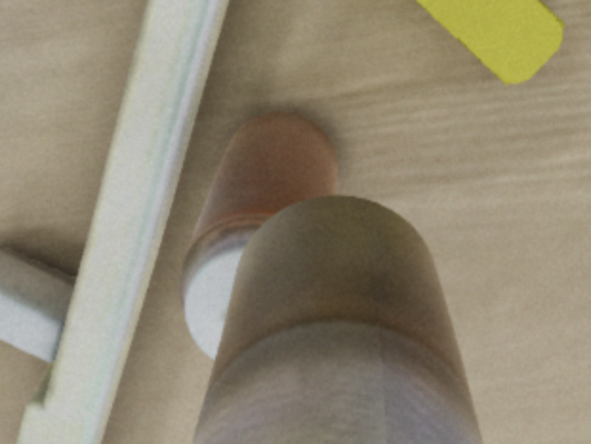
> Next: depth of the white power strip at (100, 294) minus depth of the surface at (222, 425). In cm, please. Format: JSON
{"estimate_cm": 27.1}
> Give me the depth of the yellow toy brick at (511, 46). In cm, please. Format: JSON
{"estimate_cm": 37.0}
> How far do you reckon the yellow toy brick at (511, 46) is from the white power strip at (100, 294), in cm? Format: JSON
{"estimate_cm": 18.7}
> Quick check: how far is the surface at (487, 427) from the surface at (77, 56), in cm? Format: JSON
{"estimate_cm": 25.2}
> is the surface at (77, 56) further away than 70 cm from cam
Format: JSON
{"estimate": false}
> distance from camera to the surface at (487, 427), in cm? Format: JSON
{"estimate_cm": 48.8}
